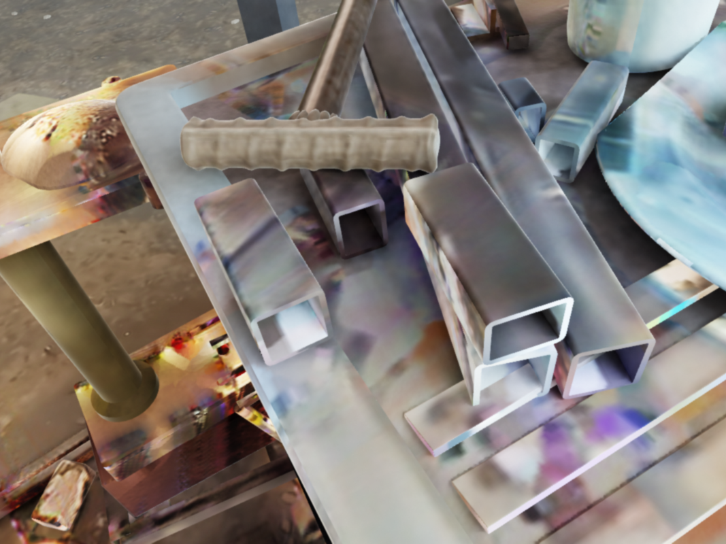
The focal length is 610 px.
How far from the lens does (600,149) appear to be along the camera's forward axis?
0.241m

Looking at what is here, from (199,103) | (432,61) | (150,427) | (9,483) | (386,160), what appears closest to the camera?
(386,160)

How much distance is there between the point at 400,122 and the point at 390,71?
0.239 ft

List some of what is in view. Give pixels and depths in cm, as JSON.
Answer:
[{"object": "metal tube offcut", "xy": [275, 279], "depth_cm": 18.5}, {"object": "short square tube", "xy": [588, 116], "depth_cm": 24.9}, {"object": "square steel tube", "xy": [481, 275], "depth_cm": 16.5}, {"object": "dark square tube", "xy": [349, 211], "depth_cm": 22.1}]

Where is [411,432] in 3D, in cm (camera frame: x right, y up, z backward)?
(1.5, -4.9, -18.6)

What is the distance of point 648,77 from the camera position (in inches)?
11.75

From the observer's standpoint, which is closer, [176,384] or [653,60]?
[653,60]

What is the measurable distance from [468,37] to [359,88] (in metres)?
0.071

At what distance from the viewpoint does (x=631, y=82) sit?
11.71 inches

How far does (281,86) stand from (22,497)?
117.2 cm

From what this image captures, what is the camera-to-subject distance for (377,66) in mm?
284

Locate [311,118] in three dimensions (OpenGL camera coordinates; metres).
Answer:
(-0.019, 0.058, -0.228)

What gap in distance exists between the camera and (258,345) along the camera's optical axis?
7.28 inches

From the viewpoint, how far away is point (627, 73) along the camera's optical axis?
10.65 inches

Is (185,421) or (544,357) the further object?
(185,421)

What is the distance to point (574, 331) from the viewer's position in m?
0.174

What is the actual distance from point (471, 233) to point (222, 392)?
714mm

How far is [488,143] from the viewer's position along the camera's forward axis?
0.236 meters
